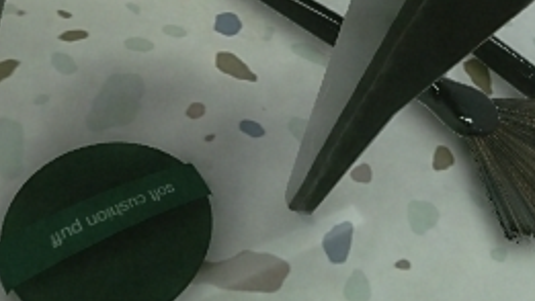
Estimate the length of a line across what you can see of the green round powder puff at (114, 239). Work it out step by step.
Physical span ≈ 5.2 cm
Edge pixels: (14, 196), (196, 275)
Span in pixels = √((196 − 14)² + (275 − 196)²) = 198 px
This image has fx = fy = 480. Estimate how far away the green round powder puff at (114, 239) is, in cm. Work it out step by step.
Distance from the camera = focal length × physical span ÷ span in pixels = 480 × 5.2 ÷ 198 = 12.6 cm
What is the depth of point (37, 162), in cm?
13.9
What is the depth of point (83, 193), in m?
0.130
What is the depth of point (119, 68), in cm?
17.3
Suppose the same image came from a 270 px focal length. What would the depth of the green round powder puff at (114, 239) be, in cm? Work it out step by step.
Distance from the camera = focal length × physical span ÷ span in pixels = 270 × 5.2 ÷ 198 = 7.1 cm
